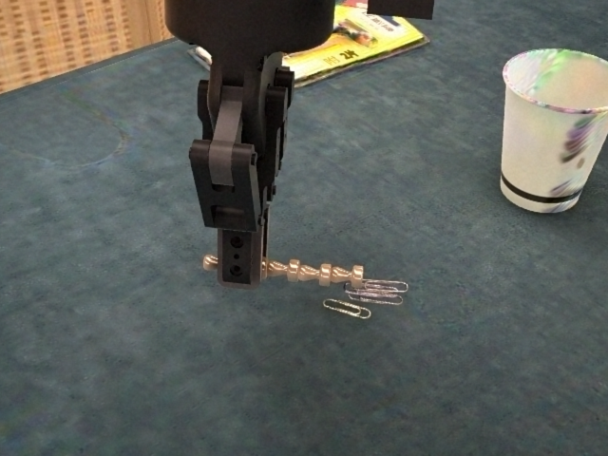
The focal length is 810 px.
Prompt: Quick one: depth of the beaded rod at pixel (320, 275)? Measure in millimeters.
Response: About 410 mm.

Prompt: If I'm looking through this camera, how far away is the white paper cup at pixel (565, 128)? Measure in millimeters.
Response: About 486 mm.

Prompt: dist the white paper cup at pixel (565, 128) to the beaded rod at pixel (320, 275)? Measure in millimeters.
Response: About 188 mm.

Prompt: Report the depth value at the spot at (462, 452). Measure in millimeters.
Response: About 397 mm.

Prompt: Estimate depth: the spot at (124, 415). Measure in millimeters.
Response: About 413 mm.

